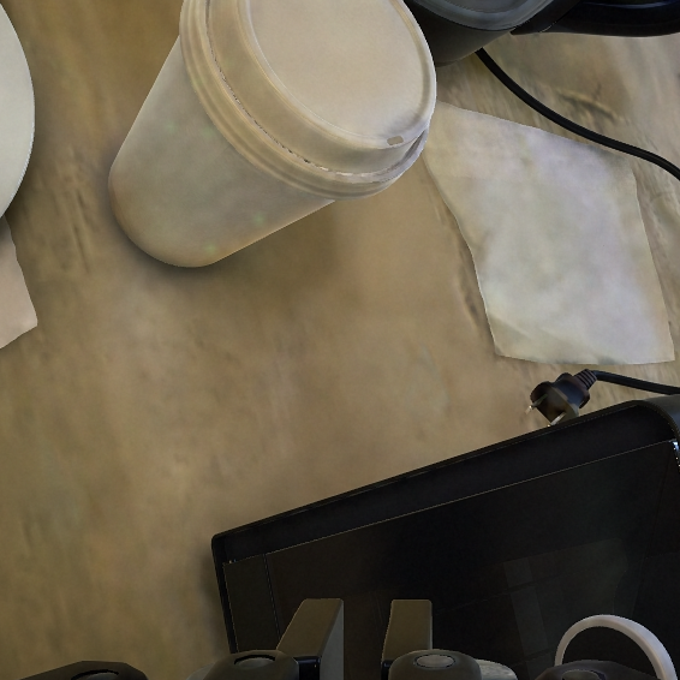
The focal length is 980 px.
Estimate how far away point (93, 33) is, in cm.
39.9
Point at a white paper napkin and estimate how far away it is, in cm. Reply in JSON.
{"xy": [517, 191], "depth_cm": 53.2}
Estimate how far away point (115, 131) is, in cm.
39.2
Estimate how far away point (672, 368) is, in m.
0.573
